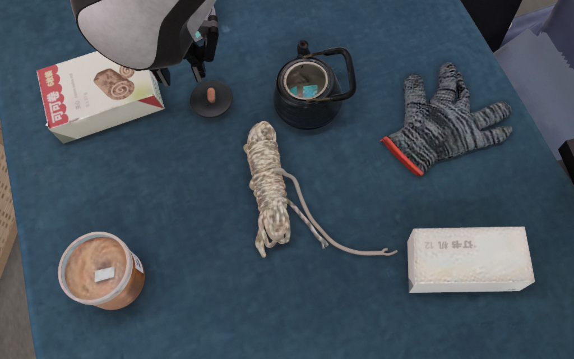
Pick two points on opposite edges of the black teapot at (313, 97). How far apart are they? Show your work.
Physical size ≈ 10.8 cm
Opposite edges: (307, 130), (322, 51)
Apparent size = √((322 − 307)² + (130 − 51)²) = 80 px
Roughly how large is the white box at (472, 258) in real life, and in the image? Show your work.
Physical size ≈ 13.6 cm
Opposite edges: (408, 260), (530, 258)
Apparent size = √((530 − 408)² + (260 − 258)²) = 122 px
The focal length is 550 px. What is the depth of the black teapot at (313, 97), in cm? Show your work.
Depth = focal length × physical size / apparent size = 550 × 10.8 / 80 = 74.2 cm
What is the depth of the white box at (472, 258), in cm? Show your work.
Depth = focal length × physical size / apparent size = 550 × 13.6 / 122 = 61.3 cm
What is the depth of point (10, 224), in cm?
145.4
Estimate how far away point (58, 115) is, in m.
0.745
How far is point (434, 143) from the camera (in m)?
0.727
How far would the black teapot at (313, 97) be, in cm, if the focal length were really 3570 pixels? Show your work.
Depth = focal length × physical size / apparent size = 3570 × 10.8 / 80 = 481.9 cm
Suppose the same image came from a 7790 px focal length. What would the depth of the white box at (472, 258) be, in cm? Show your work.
Depth = focal length × physical size / apparent size = 7790 × 13.6 / 122 = 868.4 cm
